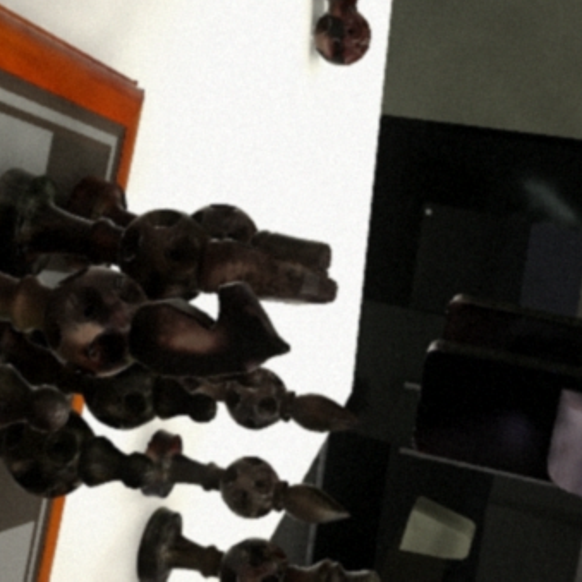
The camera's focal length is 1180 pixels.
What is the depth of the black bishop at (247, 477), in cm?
50.3
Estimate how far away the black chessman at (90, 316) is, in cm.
27.3
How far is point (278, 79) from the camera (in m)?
0.602
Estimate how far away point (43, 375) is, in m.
0.306
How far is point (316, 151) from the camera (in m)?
0.704
